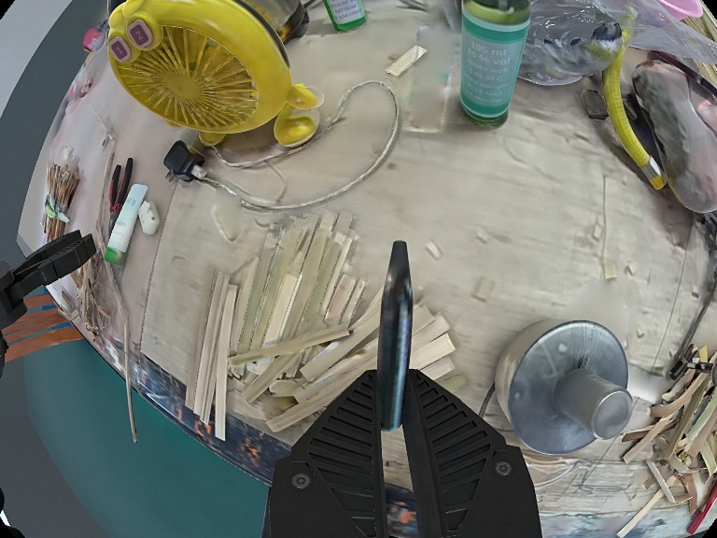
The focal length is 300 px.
Question: I need to line up with the silver-grey metal cylinder at (x=515, y=378). How far sideways, in inches?
Answer: 3.6 to the right

Question: alignment move for the yellow desk fan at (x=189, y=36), in inches?
Answer: 6.1 to the left / 8.2 up

Question: Determine if the end effector, advanced 1 inch along its pointing direction, would still be short of the silver-grey metal cylinder at (x=515, y=378).
Answer: yes

Question: Tell me the along-axis distance from the gripper's tips to the yellow desk fan. Give it in inches. Just the number.
Answer: 5.7

